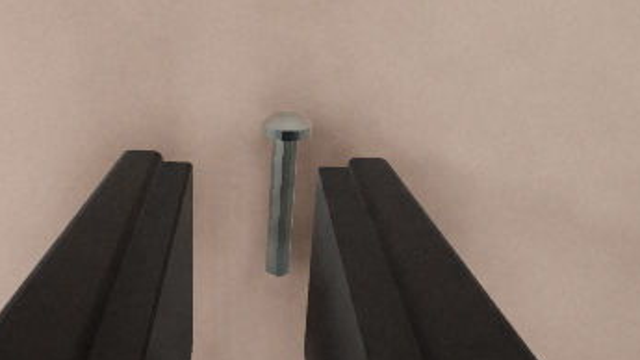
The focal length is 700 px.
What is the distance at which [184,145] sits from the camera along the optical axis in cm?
8.1

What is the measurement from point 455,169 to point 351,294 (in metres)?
0.04

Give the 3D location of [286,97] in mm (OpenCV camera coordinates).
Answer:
(-4, -9, 80)

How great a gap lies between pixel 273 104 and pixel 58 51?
0.081ft

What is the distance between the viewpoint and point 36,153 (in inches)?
3.14

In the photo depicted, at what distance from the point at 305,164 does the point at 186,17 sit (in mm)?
22

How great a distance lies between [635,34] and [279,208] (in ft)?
0.14

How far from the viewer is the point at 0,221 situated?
0.270ft

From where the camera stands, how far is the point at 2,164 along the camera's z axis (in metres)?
0.08

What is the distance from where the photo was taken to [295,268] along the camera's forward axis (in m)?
0.09

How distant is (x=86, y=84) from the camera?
3.05 inches

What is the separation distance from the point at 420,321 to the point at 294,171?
40 mm

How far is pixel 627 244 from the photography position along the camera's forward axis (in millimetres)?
90

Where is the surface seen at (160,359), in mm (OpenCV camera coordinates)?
(-11, 12, 45)

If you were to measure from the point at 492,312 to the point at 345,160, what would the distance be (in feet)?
0.14

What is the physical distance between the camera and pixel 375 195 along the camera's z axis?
0.06 metres

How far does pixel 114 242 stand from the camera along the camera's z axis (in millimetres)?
49

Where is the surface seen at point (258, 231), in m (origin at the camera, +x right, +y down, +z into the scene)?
(-0.008, 0.006, 0.086)
